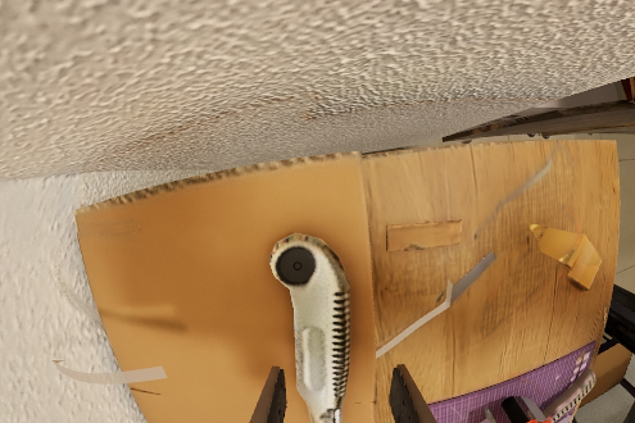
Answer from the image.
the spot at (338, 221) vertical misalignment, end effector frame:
80 mm up
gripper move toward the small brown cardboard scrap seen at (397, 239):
60 mm right, 56 mm up and 135 mm forward
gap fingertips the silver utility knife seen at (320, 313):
48 mm
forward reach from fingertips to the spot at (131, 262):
63 mm
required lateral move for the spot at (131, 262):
Left
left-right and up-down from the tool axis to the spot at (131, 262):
158 mm left and 49 mm up
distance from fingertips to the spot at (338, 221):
95 mm
